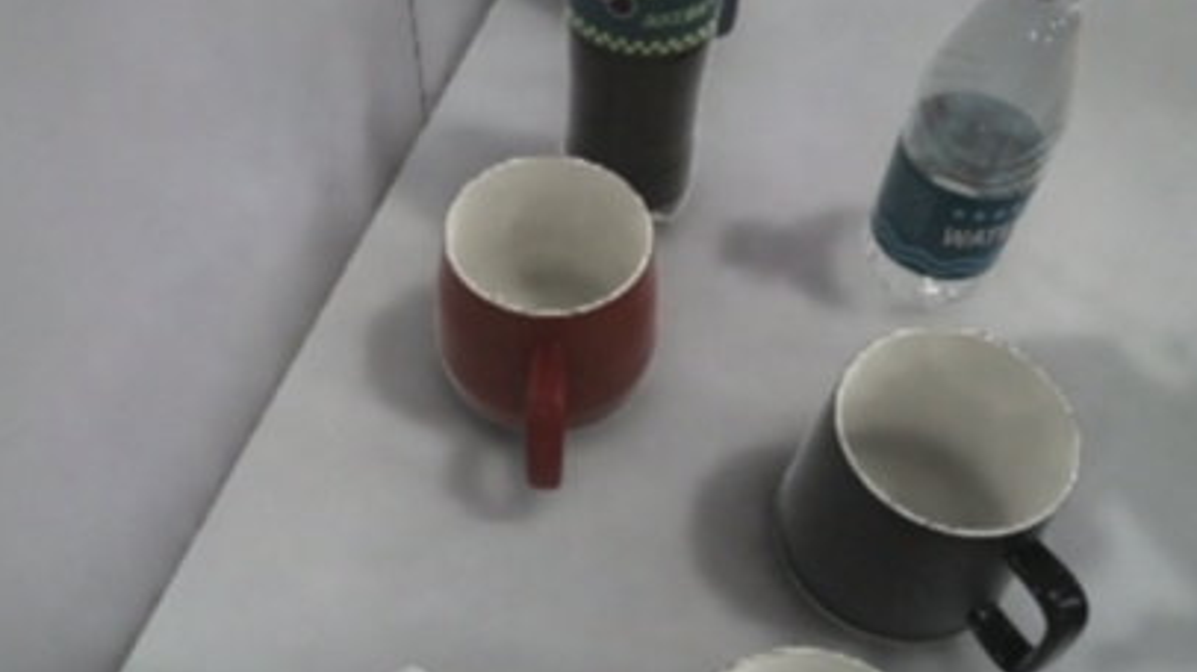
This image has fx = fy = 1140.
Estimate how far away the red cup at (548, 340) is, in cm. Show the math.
Physical size ≈ 13.3 cm
Edges: (548, 156), (548, 492)
Apparent size = 492 − 156 = 336 px
Distance from the camera = focal length × physical size ÷ apparent size = 1140 × 13.3 ÷ 336 = 45.1 cm
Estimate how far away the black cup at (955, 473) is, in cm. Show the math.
Physical size ≈ 11.5 cm
Edges: (908, 642), (994, 339)
Apparent size = √((994 − 908)² + (642 − 339)²) = 315 px
Distance from the camera = focal length × physical size ÷ apparent size = 1140 × 11.5 ÷ 315 = 41.6 cm
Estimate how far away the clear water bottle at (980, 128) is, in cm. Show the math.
Physical size ≈ 5.7 cm
Edges: (911, 102), (1052, 157)
Apparent size = √((1052 − 911)² + (157 − 102)²) = 151 px
Distance from the camera = focal length × physical size ÷ apparent size = 1140 × 5.7 ÷ 151 = 43.0 cm
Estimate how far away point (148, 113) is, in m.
0.35
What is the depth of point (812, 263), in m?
0.53
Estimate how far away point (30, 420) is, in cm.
33.4
